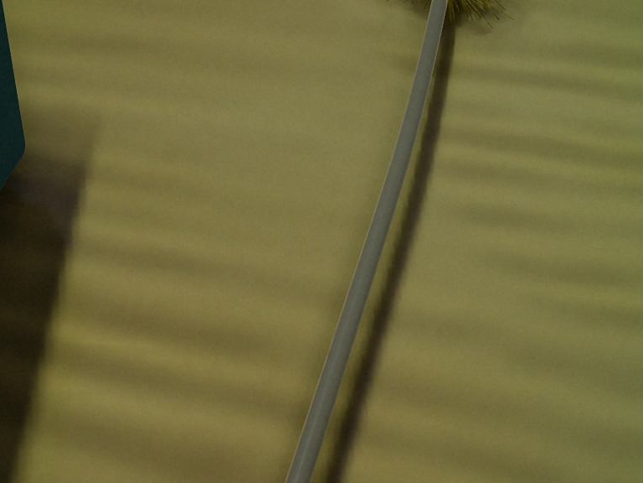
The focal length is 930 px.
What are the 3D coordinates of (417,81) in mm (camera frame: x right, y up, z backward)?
(9, 15, -89)

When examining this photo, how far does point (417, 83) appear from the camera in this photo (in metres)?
0.089

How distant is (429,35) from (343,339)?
3.8cm

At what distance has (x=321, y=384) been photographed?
6.7 centimetres

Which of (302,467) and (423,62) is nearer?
(302,467)

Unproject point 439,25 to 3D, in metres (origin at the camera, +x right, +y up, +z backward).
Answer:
(0.012, 0.022, -0.096)

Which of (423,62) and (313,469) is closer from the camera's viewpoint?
(313,469)

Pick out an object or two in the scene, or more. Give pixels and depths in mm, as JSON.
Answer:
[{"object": "tube brush", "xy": [382, 211], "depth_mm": 78}]

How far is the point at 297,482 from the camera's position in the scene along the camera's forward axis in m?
0.062

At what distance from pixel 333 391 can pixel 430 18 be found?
0.151 ft

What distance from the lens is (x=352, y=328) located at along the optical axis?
0.070 meters

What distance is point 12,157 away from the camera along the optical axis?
84mm

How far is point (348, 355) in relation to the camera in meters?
0.069

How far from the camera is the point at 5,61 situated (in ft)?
0.266

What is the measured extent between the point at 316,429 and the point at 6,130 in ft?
0.131

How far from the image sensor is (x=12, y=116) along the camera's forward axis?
0.274 feet

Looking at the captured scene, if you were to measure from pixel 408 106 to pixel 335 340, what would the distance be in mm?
27
